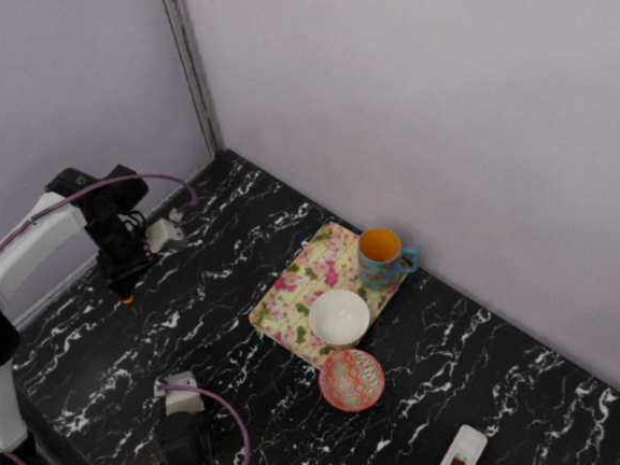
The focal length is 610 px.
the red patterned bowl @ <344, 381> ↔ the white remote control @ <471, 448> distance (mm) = 249
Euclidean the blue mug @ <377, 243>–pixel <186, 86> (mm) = 545
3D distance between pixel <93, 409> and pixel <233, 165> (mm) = 637
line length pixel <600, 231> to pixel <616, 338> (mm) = 258
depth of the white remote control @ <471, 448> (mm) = 1057
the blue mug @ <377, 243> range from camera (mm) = 1252
